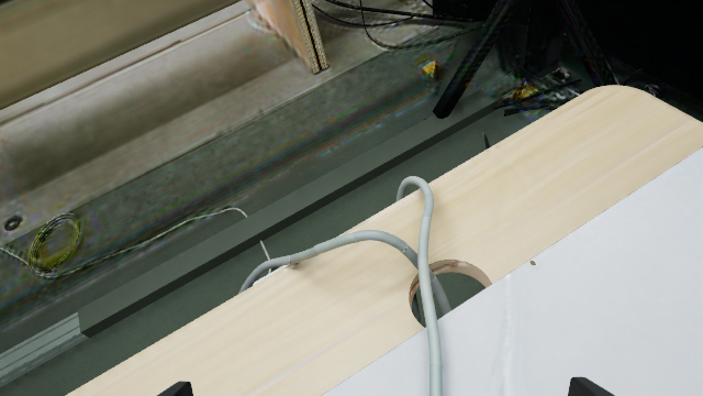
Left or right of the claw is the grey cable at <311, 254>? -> left
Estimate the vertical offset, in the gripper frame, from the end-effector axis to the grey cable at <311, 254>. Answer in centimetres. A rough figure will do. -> 7 down
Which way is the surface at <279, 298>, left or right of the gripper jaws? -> left
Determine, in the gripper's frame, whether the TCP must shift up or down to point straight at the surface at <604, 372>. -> down
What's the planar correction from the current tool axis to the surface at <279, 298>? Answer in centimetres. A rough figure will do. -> 7 left, 11 down
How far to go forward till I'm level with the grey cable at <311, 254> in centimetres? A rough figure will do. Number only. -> 20
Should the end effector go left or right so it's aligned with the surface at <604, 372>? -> right
